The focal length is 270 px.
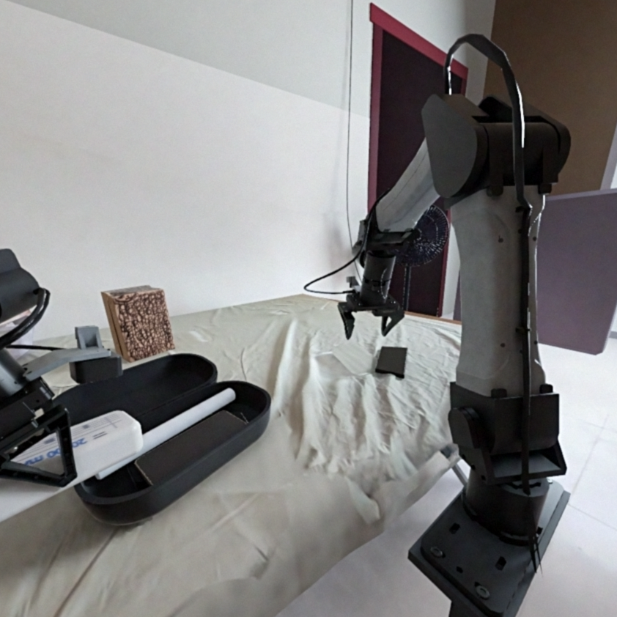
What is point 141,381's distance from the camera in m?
0.57

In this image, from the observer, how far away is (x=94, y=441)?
0.864 ft

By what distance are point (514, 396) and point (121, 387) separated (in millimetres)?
662

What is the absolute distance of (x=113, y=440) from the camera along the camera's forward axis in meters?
0.27

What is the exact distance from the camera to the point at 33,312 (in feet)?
0.79

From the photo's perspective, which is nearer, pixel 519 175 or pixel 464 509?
pixel 519 175

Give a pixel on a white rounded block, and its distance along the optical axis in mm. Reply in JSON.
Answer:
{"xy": [117, 433], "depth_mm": 280}

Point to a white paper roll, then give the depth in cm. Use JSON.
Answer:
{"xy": [165, 431], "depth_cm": 40.6}

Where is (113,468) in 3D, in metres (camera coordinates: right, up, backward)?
(-0.274, -0.229, -0.345)

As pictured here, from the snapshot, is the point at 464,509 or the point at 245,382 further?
the point at 245,382

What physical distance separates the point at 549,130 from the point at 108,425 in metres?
0.54

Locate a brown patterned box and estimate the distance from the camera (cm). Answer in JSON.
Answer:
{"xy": [132, 308], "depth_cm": 75.3}

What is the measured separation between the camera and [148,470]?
0.34m

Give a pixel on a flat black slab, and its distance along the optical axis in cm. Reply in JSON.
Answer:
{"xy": [386, 357], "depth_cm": 74.3}

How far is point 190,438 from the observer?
0.41 meters

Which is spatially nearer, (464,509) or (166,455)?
(464,509)

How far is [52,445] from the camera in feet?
0.84

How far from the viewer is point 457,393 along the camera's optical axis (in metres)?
0.30

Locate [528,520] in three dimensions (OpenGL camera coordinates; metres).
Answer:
(0.203, -0.201, -0.252)

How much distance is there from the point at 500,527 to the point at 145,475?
0.42 meters

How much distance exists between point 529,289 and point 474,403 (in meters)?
0.12
